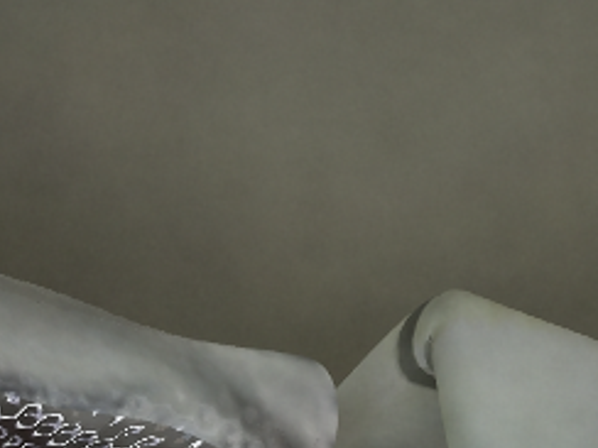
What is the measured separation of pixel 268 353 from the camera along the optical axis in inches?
22.28

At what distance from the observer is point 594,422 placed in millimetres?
565

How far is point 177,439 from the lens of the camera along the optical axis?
55.4 cm

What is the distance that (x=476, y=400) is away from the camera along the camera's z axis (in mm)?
563

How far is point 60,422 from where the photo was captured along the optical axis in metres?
0.55

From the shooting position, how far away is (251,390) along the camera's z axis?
561 millimetres

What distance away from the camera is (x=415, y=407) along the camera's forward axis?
58.0 cm

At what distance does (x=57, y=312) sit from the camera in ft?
1.81

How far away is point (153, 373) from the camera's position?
0.56 m
